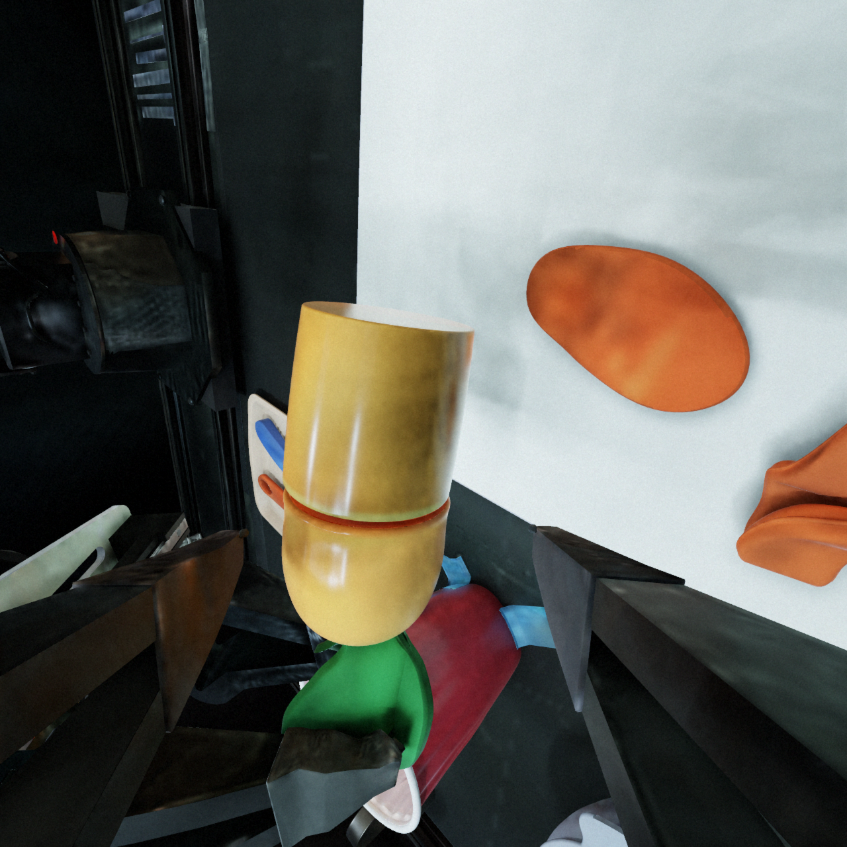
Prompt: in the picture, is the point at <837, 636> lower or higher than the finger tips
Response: lower

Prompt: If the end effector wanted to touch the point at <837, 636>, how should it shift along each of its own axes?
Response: 6.2in right, then 2.9in down, then 1.6in forward

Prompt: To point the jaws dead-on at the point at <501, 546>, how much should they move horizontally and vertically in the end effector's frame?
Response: 2.2in right, then 4.7in down

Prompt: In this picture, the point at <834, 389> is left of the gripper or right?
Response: right

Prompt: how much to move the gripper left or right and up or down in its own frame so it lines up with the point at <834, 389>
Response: 5.6in right, then 0.5in up

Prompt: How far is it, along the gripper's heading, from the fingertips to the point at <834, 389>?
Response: 2.4in

